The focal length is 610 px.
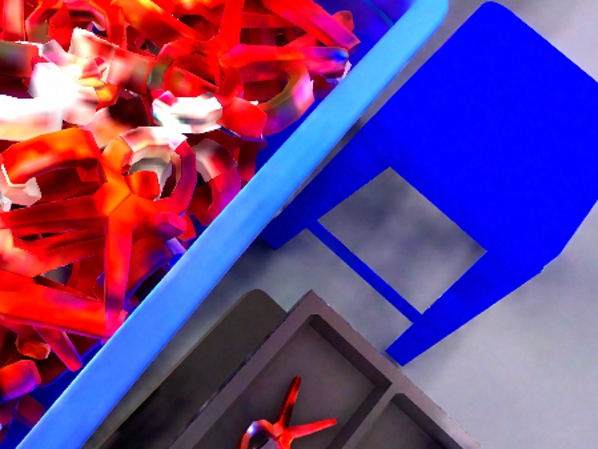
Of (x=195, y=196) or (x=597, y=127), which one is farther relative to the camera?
(x=597, y=127)

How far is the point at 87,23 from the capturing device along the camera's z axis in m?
0.249

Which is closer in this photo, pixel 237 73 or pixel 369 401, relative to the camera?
pixel 237 73

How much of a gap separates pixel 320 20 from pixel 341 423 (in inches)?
13.79

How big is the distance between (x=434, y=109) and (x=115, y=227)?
0.630 metres

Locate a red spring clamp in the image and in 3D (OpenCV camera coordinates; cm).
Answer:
(23, 253), at (-9.6, 1.0, 20.6)

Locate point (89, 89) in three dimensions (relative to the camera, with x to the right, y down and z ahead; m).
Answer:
(-0.077, -0.050, 0.222)

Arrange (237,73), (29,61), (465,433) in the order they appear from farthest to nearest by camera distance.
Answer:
1. (465,433)
2. (237,73)
3. (29,61)

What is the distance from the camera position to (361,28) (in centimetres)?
30.7

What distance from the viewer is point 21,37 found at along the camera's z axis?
0.758 ft

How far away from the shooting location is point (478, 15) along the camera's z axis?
33.73 inches

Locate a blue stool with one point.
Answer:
(466, 135)

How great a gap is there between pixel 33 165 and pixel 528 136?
0.712 m

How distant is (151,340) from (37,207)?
6.3 centimetres

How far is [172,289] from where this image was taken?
0.642 feet

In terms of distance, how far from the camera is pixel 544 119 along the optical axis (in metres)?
0.820

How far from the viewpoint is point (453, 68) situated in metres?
0.813

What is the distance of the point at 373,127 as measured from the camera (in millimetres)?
785

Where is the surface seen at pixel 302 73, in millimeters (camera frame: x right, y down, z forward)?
(1, -59, 244)
